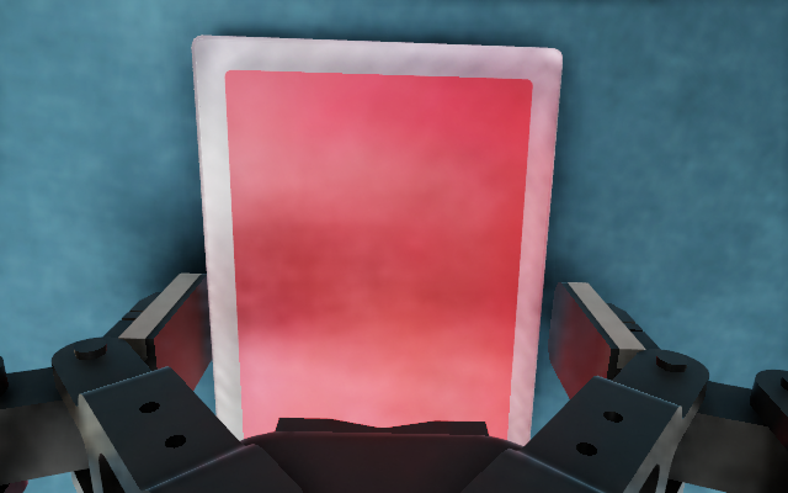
Q1. Does the extended centerline of the gripper come within 0.05 m of pixel (773, 365)?
A1. no

Q2. Tell me the end-effector-frame translation to pixel (743, 237). I need it in m. No need to be exact.
A2. right: 0.10 m, then up: 0.02 m, then forward: 0.01 m

Q3. Say how the jaws should travel, in their own frame, to arrive at pixel (768, 244). I need it in m. No need to be exact.
A3. right: 0.10 m, then up: 0.01 m, then forward: 0.01 m

Q4. How far is pixel (773, 365) from where the picture was taken? I need it in m. No need to be exact.
A4. about 0.17 m

